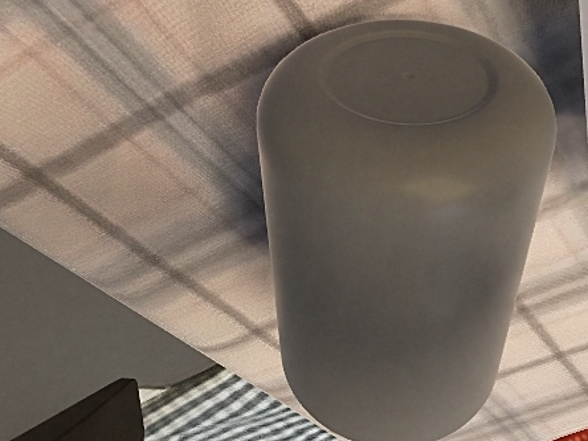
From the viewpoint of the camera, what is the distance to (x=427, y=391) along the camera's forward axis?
156 mm

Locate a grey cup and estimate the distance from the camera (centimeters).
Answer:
[382,233], 11.6 centimeters

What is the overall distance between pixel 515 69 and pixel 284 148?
2.18 inches

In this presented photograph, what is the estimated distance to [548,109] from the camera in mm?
122

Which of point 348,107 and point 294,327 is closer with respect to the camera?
point 348,107

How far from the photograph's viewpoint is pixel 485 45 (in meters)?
0.134

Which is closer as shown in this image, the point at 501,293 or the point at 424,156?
the point at 424,156

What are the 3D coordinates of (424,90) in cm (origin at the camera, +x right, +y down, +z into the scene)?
(2.8, -2.8, 12.4)

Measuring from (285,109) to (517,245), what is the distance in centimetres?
6.0

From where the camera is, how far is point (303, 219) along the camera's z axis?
0.126 metres

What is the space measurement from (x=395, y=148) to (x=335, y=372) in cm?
7.1

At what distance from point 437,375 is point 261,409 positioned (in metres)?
0.575

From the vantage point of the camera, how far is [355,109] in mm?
121

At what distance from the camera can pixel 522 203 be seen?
0.119 m

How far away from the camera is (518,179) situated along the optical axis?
0.113 metres

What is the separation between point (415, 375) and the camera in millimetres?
150

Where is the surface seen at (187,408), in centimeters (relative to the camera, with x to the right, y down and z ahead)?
(-11.2, 20.0, 68.5)

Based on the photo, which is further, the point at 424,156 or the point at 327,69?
the point at 327,69
